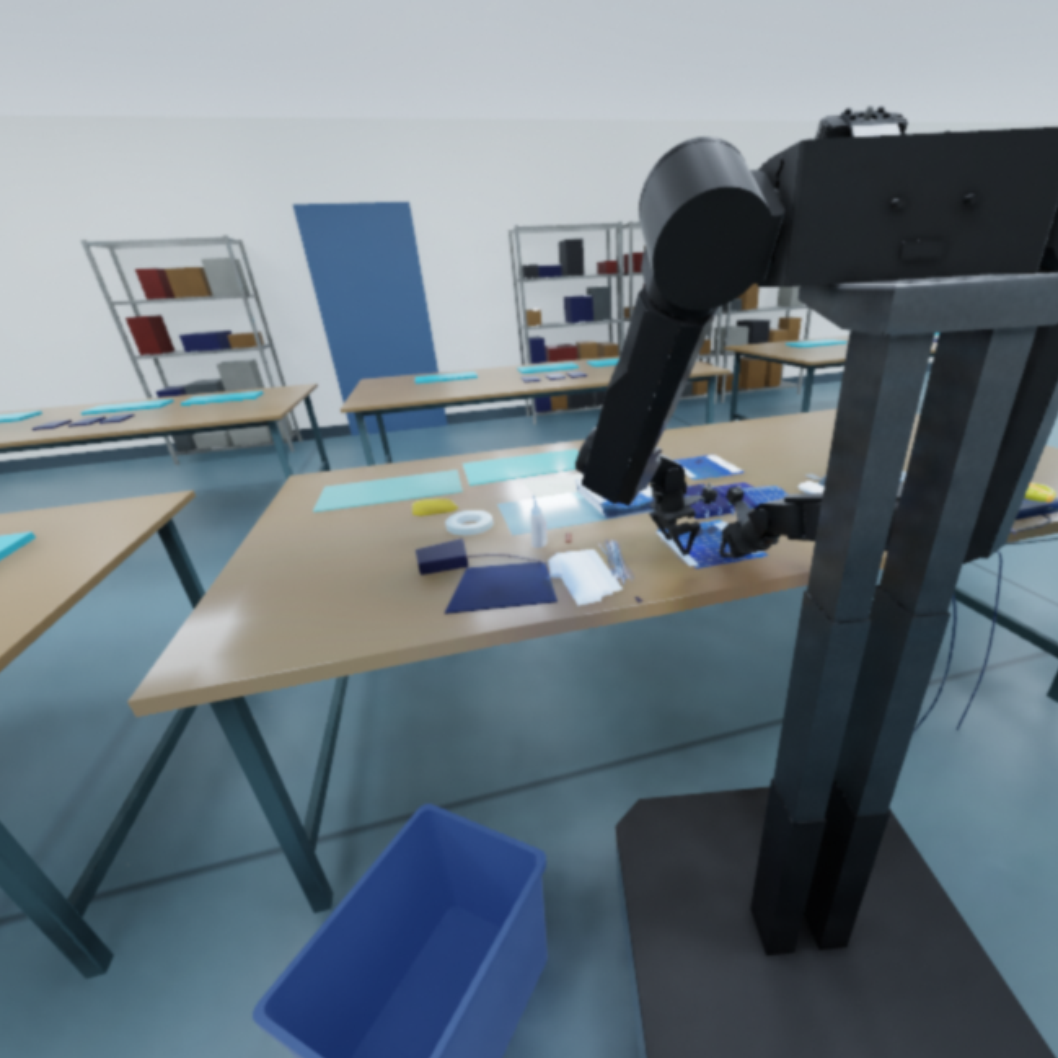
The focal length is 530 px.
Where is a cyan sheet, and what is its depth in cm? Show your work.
Position in the image: (379, 494)
Opposite edges: (318, 499), (459, 480)
Apparent size = sqrt((459 - 318)**2 + (499 - 480)**2) = 142 px
Physical size ~ 42.7 cm
Depth = focal length * physical size / apparent size = 530 * 42.7 / 142 = 159.4 cm
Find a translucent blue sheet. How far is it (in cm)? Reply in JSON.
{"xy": [558, 509], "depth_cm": 146.4}
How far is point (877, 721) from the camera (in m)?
0.70
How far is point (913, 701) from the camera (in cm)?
67.5
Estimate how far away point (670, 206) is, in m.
0.50
